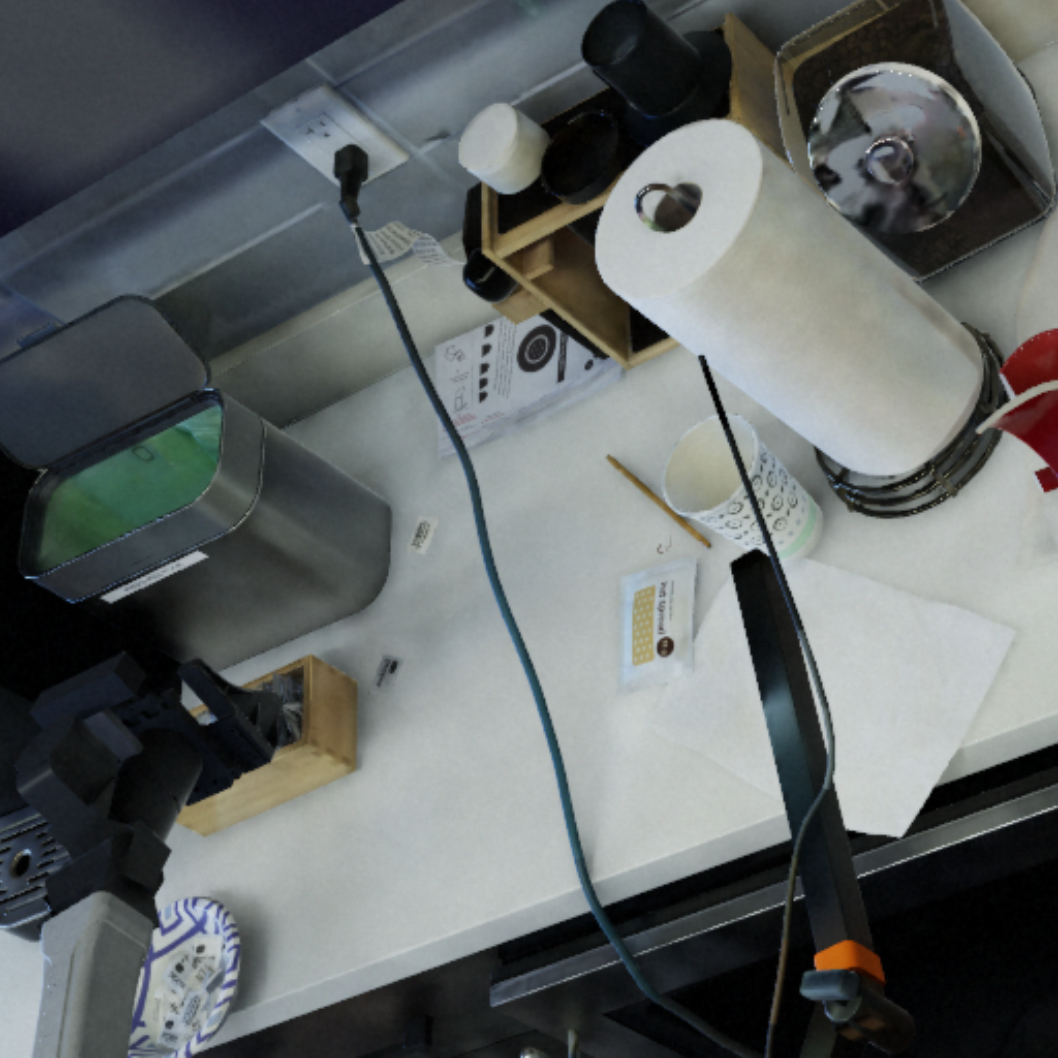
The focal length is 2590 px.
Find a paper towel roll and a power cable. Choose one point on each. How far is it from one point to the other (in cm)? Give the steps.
Paper towel roll: at (732, 267), depth ~ 174.0 cm
Power cable: at (476, 488), depth ~ 207.6 cm
Gap across the image ~ 25.0 cm
Depth gap = 207.6 - 174.0 = 33.6 cm
Distance = sqrt(gap across the image**2 + depth gap**2) = sqrt(25.0**2 + 33.6**2) = 41.9 cm
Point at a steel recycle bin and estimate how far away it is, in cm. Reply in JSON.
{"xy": [242, 542], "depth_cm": 219.1}
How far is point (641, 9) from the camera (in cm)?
198.6
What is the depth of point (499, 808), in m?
2.075
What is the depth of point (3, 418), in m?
2.268
